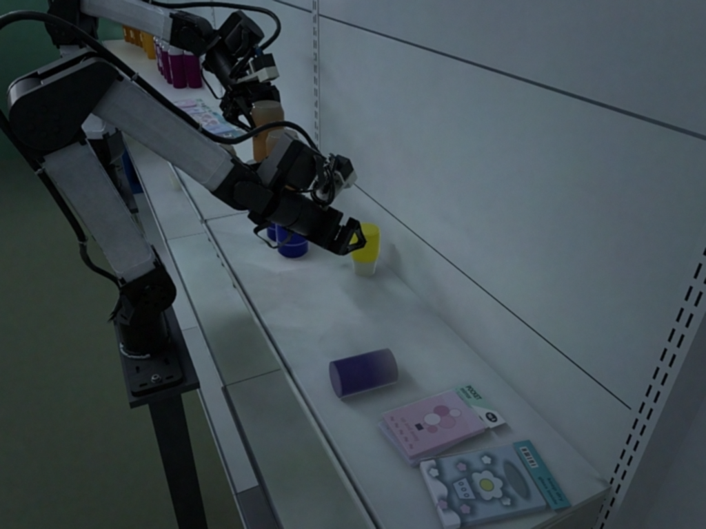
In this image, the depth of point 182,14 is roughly 1076 mm.
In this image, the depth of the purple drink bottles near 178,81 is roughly 2220 mm.
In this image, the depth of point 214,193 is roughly 733 mm.
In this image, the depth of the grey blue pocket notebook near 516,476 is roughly 653 mm.
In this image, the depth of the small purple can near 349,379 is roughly 746 mm.
